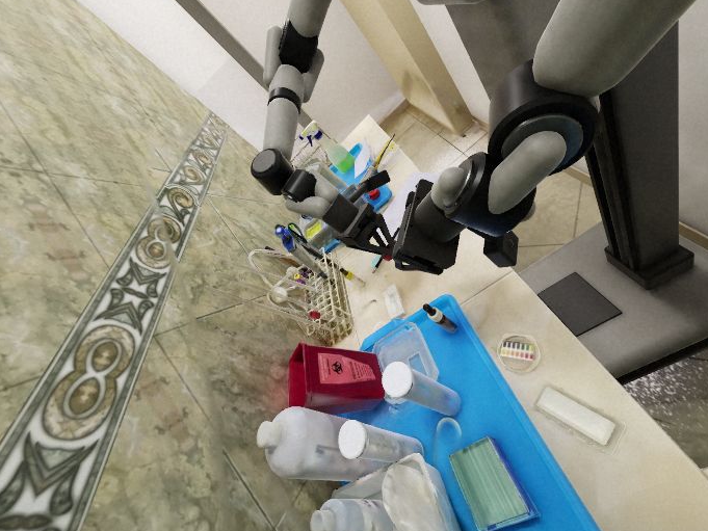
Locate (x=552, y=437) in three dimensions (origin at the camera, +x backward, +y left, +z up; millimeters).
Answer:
(-357, -241, -211)

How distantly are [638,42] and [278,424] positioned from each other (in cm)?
45.7

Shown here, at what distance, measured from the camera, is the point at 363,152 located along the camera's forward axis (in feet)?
3.42

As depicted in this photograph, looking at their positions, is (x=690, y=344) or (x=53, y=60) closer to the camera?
(x=53, y=60)

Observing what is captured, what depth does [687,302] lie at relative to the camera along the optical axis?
0.86 m

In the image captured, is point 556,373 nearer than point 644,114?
Yes

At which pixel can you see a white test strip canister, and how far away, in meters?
(421, 396), 0.372 meters

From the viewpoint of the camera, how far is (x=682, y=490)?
0.914 feet

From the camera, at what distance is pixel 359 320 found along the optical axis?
0.68 metres

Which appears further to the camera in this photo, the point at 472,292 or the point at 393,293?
the point at 393,293

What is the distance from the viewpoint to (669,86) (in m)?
0.53

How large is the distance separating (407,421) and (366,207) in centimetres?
36.2

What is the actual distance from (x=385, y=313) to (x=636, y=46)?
0.53 metres

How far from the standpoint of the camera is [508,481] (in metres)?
0.34

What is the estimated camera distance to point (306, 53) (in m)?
0.57

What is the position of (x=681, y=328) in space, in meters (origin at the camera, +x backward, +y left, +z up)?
(-0.844, -0.922, -0.181)

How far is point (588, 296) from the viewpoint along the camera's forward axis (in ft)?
3.35

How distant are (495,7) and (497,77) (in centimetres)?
13.2

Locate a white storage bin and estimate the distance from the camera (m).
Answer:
[372,488], 0.440 m
